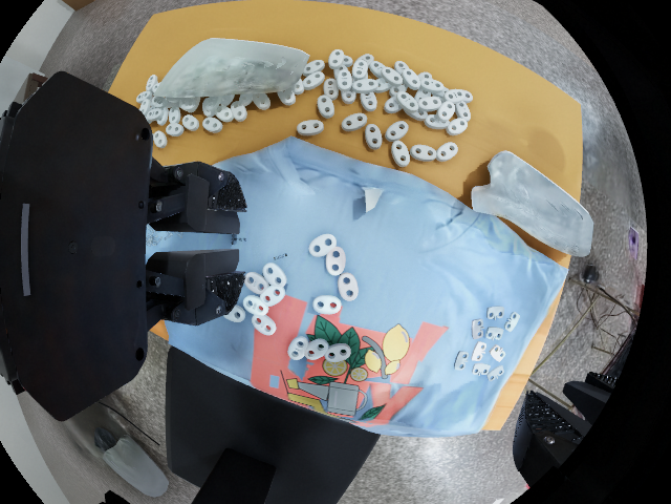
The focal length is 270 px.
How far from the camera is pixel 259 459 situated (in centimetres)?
53.0

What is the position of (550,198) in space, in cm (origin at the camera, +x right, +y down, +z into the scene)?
(16.4, -4.0, 15.2)

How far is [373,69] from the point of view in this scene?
0.20 m

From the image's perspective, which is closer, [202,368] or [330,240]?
[330,240]

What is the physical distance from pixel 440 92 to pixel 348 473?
0.78m

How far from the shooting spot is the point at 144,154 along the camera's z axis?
61 mm

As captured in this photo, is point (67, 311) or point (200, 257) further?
point (200, 257)

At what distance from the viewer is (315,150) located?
196mm

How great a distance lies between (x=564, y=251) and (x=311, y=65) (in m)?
0.27

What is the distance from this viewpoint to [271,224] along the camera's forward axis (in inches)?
8.29

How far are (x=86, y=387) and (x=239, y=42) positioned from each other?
9.86 inches

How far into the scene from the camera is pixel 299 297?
0.21 meters

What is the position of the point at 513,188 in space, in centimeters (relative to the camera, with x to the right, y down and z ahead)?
(13.6, -4.9, 16.8)

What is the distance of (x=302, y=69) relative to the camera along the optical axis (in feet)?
0.60

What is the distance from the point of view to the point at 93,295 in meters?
0.05

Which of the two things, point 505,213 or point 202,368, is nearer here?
point 505,213

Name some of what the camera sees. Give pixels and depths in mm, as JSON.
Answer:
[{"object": "translucent plastic bag", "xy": [511, 188], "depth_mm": 169}]

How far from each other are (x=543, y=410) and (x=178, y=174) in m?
0.22
